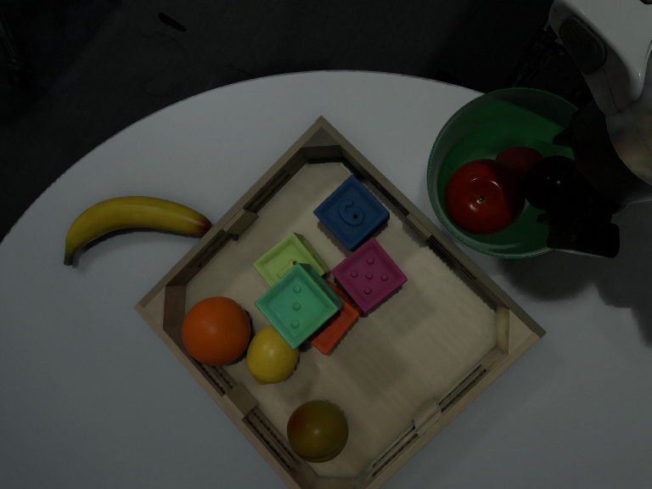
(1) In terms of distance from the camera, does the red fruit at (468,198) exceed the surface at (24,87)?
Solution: nope
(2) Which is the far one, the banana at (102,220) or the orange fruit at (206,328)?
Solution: the banana
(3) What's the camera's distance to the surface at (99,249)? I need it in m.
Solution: about 0.518 meters
